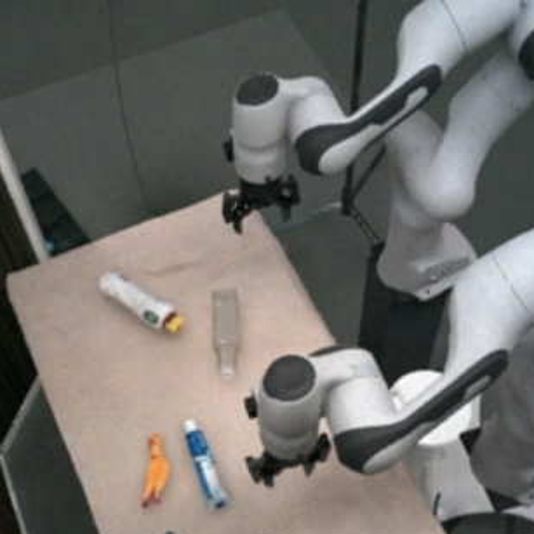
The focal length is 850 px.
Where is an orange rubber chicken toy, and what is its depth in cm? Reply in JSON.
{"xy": [153, 442], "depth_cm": 173.8}
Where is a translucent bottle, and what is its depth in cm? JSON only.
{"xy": [220, 308], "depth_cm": 184.8}
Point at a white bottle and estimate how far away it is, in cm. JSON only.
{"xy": [131, 296], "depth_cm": 188.7}
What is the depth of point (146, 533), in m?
1.660
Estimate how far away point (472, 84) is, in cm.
151.7
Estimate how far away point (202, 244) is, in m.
2.019
